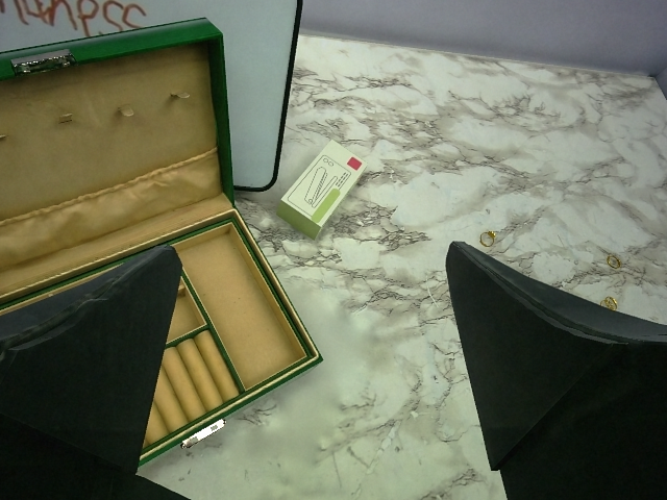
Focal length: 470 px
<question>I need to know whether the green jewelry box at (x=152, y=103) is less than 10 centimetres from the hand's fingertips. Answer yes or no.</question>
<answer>No.</answer>
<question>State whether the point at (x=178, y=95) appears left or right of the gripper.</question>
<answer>left</answer>
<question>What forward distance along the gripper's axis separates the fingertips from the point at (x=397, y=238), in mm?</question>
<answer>248</answer>
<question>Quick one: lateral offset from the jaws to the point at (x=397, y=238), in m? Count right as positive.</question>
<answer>0.086</answer>
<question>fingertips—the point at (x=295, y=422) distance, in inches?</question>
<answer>13.6</answer>
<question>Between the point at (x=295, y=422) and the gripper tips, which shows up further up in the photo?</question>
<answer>The gripper tips.</answer>
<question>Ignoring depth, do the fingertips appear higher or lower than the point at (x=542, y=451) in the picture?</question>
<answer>Higher.</answer>
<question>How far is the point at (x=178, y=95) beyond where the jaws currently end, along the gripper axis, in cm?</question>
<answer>21.1</answer>
